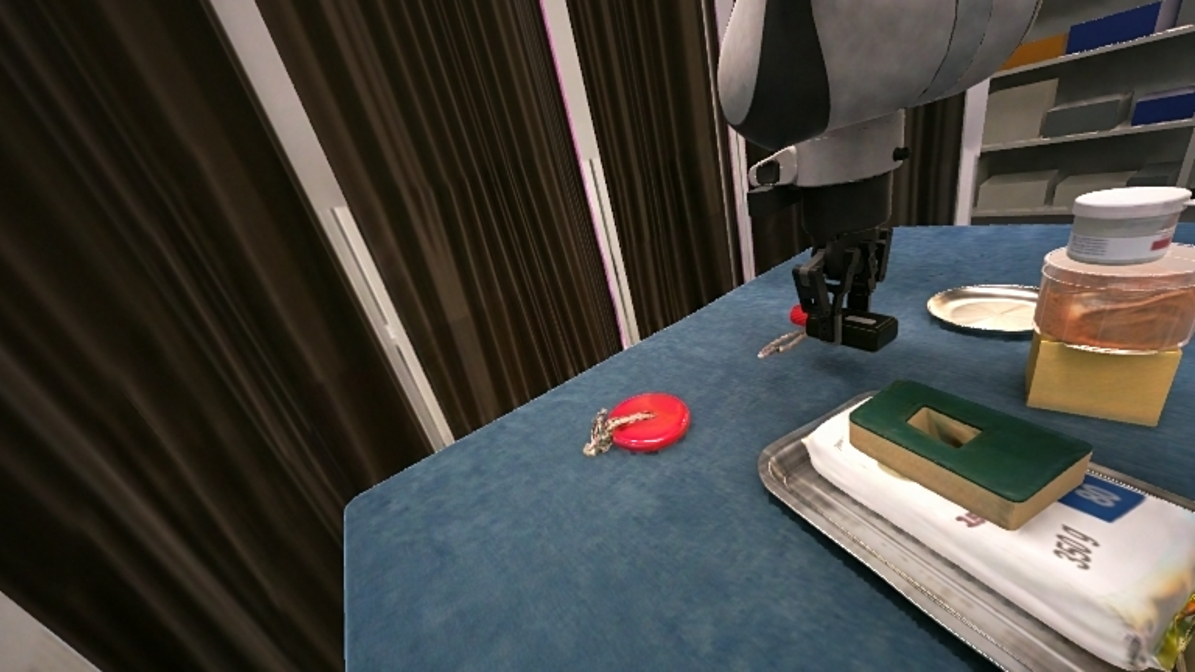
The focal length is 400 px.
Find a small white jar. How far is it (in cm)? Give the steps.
Location: (1086, 238)
Opposite edges: (1122, 219), (1124, 265)
Size in pixels = √((1124 - 1122)² + (265 - 219)²) = 46 px
Actual size ≈ 3.4 cm
Depth = focal length · actual size / size in pixels = 400 · 3.4 / 46 = 29.6 cm
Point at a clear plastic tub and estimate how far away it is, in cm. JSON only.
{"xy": [1111, 333], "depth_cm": 30.1}
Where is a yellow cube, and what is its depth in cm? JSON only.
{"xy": [1108, 394], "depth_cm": 32.4}
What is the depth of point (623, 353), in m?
0.653
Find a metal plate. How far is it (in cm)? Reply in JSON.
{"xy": [970, 305], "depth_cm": 53.1}
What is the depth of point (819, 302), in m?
0.394
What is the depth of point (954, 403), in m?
0.284
